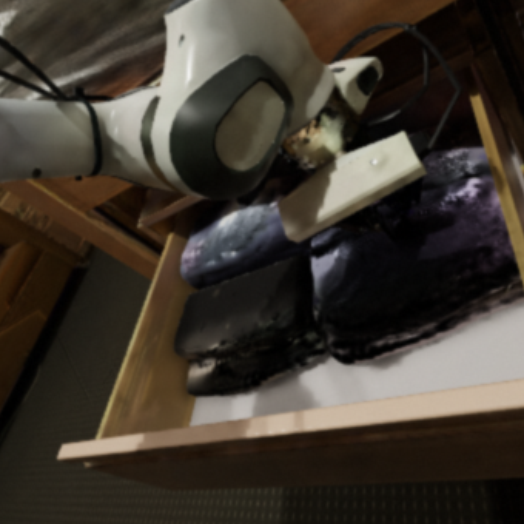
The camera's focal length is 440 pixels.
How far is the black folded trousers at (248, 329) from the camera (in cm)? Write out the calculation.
Actual span: about 17.8 cm
Edge pixels: (231, 279), (268, 382)
Span in the image = sqrt((268 - 231)^2 + (382 - 279)^2) = 109 px
Depth = focal length * actual span / span in the image = 440 * 17.8 / 109 = 71.9 cm
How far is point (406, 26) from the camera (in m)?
0.407
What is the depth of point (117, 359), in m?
2.050
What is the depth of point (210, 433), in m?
0.435
